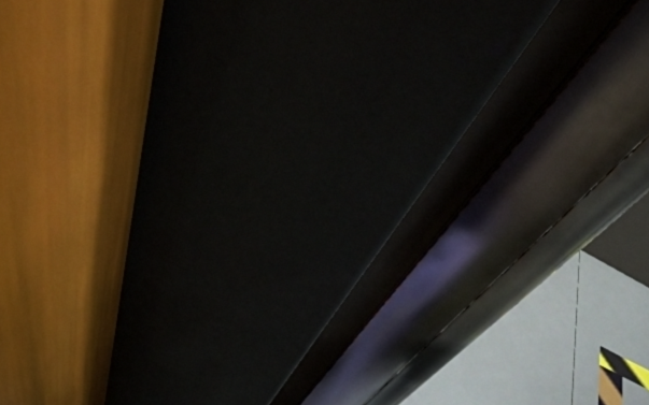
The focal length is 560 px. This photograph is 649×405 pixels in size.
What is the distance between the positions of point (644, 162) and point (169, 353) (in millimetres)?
355

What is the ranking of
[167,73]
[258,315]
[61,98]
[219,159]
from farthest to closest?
[258,315] → [219,159] → [167,73] → [61,98]

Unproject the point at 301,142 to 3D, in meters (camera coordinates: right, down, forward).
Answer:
(-0.011, -0.028, 0.269)

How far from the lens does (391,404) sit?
0.372 metres

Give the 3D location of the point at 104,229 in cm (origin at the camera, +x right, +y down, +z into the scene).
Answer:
(-12.0, 1.5, 29.4)

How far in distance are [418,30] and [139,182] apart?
0.187 metres

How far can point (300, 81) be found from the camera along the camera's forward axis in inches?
9.87

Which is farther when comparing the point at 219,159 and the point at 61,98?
the point at 219,159

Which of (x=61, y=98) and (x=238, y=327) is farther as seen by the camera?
(x=238, y=327)

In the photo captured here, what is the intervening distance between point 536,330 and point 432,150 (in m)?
0.975

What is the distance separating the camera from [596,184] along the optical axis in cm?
23.1

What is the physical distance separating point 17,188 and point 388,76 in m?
0.149

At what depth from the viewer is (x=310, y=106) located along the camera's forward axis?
256mm

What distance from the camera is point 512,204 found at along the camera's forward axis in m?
0.248

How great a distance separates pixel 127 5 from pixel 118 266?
0.191 metres

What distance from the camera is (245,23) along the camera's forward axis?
0.244 m

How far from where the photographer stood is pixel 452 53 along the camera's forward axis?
0.222 meters

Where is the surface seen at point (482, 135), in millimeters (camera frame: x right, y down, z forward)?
(66, -27, 245)

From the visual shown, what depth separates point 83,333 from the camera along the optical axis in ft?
1.131

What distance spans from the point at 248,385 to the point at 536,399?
746mm

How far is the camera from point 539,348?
1.078m

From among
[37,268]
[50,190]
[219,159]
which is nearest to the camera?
[50,190]

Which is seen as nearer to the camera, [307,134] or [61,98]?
[61,98]
